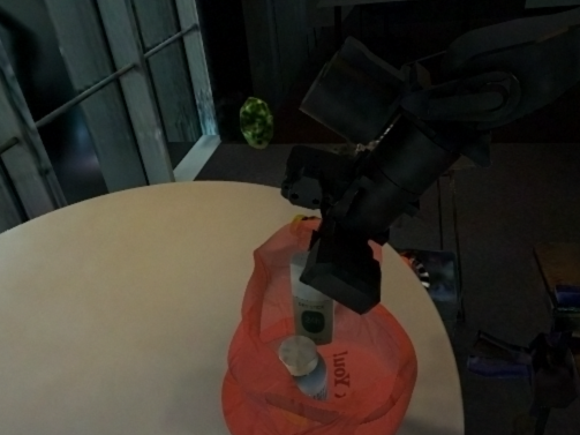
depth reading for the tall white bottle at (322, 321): 513 mm
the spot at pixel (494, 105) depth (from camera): 307 mm
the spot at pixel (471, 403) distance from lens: 1673 mm
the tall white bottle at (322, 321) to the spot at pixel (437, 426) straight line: 161 mm
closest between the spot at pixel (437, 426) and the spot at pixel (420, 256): the spot at pixel (437, 426)
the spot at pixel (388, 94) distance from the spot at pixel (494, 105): 74 mm
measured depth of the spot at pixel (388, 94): 346 mm
